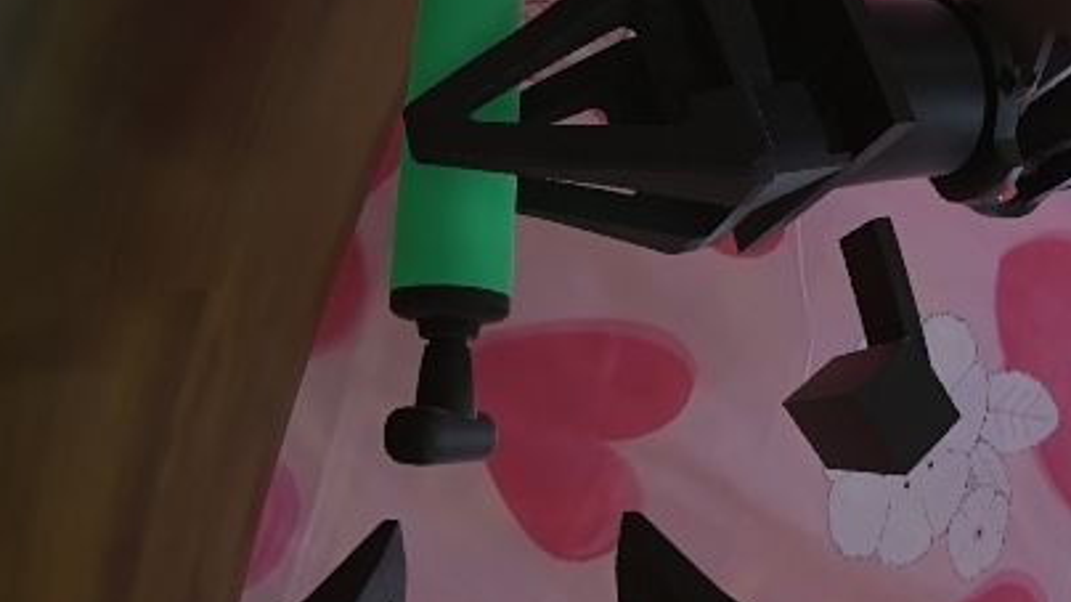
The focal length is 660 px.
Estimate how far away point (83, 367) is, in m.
0.180
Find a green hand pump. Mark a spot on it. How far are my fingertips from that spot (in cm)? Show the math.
Where the fingertips would meet: at (510, 543), depth ≈ 11.6 cm
Green hand pump: at (449, 224), depth ≈ 14.3 cm
Ahead = object depth - fingertip depth = 14.3 - 11.6 = 2.7 cm
Right of the fingertips ≈ -1.4 cm
Down from the fingertips ≈ -6.4 cm
Distance = √(ahead² + right² + down²) = √(2.7² + (-1.4)² + (-6.4)²) = 7.1 cm
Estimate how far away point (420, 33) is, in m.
0.153
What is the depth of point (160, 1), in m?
0.150
